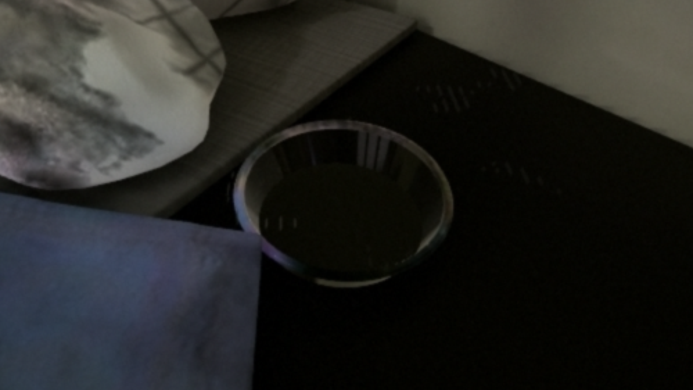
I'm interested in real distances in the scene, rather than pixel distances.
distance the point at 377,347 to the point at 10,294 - 12.7 cm.
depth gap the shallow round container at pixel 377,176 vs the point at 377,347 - 6.5 cm.
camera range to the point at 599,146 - 29.1 cm.
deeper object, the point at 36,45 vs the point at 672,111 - The point at 672,111.
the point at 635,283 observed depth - 22.2 cm.
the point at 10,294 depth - 16.5 cm.
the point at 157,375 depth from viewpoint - 14.8 cm.
